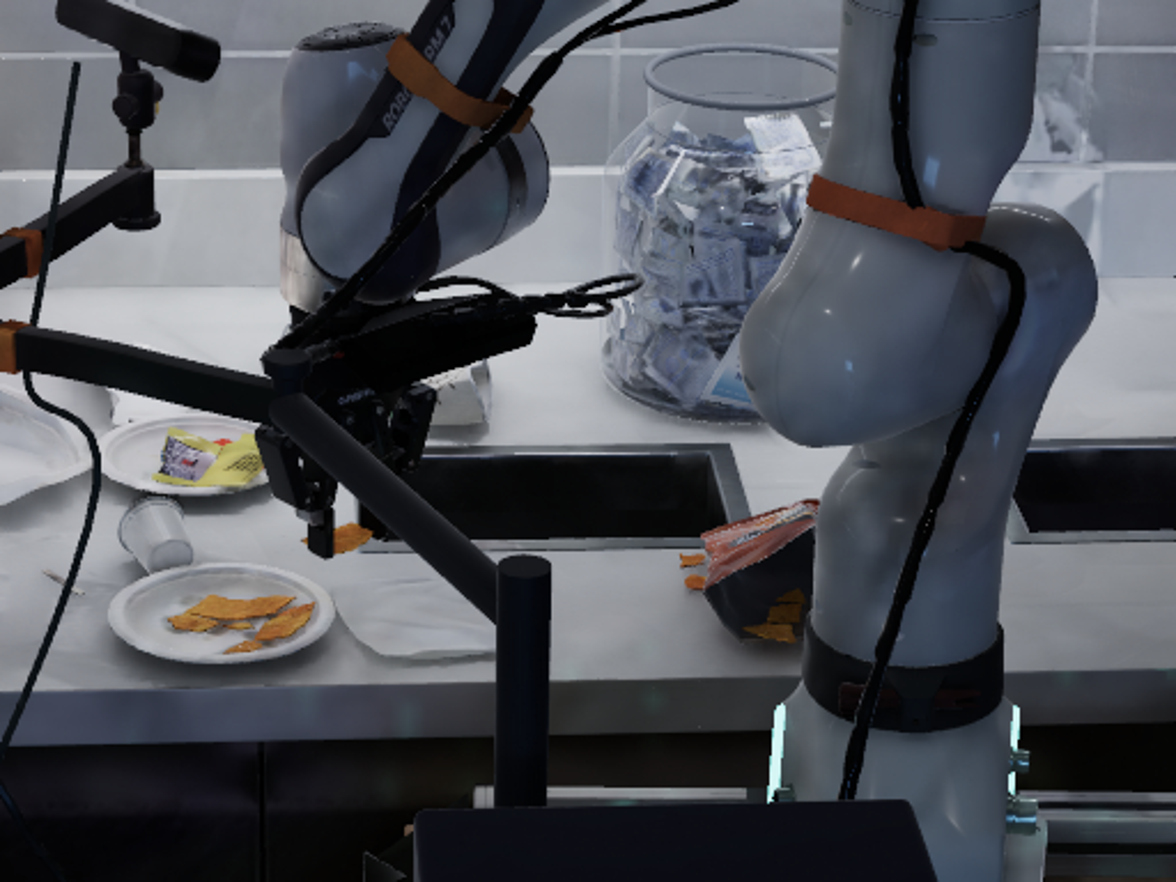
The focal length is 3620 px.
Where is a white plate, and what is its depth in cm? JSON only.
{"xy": [141, 619], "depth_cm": 246.0}
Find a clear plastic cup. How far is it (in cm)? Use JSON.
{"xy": [168, 547], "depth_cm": 251.8}
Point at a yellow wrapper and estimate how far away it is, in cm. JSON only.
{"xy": [237, 460], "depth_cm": 267.1}
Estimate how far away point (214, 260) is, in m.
3.05
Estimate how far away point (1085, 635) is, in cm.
248.7
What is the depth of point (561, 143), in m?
3.06
